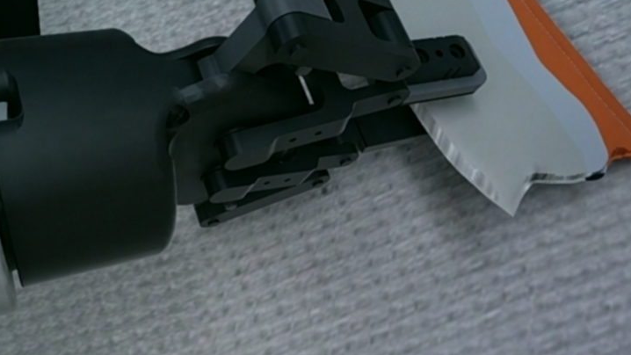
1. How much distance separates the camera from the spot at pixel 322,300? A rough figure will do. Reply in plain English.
The depth is 11 inches.
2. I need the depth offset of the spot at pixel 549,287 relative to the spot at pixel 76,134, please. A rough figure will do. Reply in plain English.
Around 4 inches deeper.
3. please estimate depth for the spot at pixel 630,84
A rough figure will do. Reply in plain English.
12 inches, roughly.
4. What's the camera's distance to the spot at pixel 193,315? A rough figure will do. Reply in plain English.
Roughly 11 inches.
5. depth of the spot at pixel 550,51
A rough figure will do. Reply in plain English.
It's roughly 11 inches from the lens.
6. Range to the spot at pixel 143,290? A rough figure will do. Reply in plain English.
The spot at pixel 143,290 sits about 12 inches away.
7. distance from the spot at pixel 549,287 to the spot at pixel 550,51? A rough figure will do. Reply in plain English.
Estimated: 4 inches.
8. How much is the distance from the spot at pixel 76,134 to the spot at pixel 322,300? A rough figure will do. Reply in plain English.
My estimate is 6 inches.
